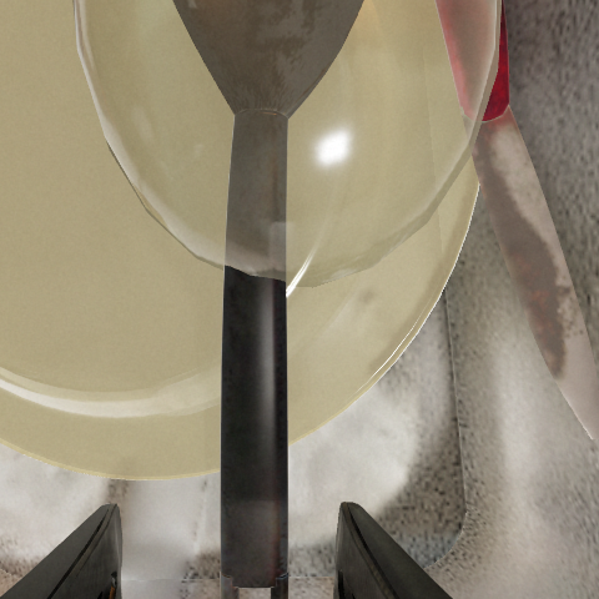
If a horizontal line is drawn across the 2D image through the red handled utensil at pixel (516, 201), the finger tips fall below it.
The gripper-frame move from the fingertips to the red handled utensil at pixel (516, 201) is 78 mm right, 62 mm up and 46 mm forward.
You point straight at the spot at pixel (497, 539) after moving 92 mm right and 54 mm down.
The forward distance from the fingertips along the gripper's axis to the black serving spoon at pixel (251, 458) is 31 mm.
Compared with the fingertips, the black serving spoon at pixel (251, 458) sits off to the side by 6 mm right.
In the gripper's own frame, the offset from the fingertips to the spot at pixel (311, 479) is 29 mm right, 42 mm down and 61 mm forward.
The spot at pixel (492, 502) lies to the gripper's right.
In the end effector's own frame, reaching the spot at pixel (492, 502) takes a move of 90 mm right, 41 mm down and 47 mm forward.
